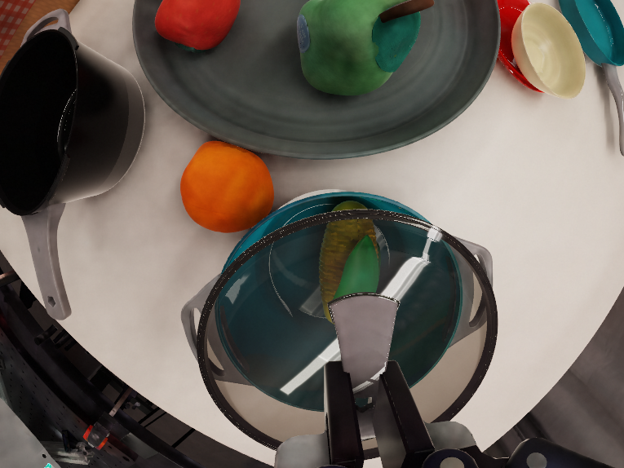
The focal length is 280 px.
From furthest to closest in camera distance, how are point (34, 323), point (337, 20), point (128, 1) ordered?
point (34, 323)
point (128, 1)
point (337, 20)

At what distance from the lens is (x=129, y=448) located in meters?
0.231

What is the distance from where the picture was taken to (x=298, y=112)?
0.167m

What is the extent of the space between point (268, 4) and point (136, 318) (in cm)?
26.9

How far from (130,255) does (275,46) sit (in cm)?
18.9

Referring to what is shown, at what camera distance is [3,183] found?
0.110m

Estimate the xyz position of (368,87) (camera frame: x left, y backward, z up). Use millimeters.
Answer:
(-29, -133, 76)

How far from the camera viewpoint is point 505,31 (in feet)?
0.499

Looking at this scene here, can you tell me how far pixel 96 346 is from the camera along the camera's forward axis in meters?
0.216

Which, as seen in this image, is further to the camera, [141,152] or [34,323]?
[34,323]

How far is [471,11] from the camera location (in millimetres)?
140

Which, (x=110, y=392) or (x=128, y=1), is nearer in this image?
(x=128, y=1)

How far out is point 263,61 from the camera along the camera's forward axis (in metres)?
0.159

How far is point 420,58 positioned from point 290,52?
0.289 ft

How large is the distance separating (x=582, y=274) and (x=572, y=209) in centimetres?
8.1

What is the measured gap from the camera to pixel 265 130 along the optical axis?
0.168 metres

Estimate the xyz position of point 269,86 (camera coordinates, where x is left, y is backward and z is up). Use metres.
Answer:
(0.027, -0.163, 0.095)

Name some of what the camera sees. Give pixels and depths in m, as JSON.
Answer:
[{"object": "small cream bowl", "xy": [556, 52], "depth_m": 0.144}, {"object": "orange fruit", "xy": [236, 199], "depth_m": 0.142}, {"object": "black pot", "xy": [82, 116], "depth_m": 0.101}]
